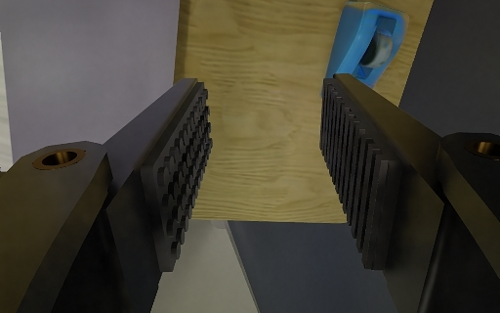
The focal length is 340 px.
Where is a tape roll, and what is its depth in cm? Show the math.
Pixel: (376, 54)
Opposite edges: (369, 45), (388, 55)
Apparent size = sqrt((388 - 369)**2 + (55 - 45)**2) = 21 px
Actual size ~ 2.1 cm
Depth = focal length * actual size / apparent size = 340 * 2.1 / 21 = 34.0 cm
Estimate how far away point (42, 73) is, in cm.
15.8
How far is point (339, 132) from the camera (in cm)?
8.0
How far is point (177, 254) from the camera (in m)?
0.061
